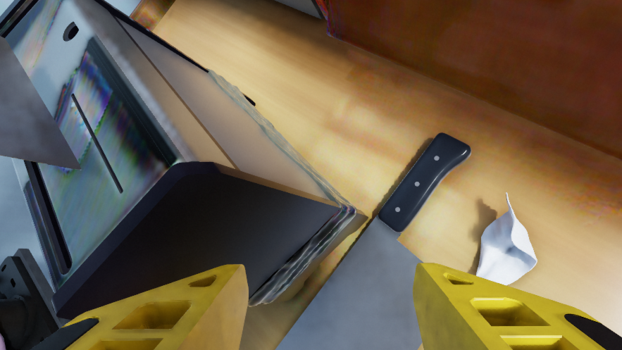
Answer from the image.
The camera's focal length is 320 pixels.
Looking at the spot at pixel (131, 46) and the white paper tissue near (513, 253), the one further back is the white paper tissue near (513, 253).
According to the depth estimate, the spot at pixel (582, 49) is 8.6 inches from the camera.
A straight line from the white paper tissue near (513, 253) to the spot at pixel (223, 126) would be 9.3 inches long.
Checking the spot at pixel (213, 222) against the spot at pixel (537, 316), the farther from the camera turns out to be the spot at pixel (213, 222).
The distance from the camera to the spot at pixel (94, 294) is 5.1 inches.
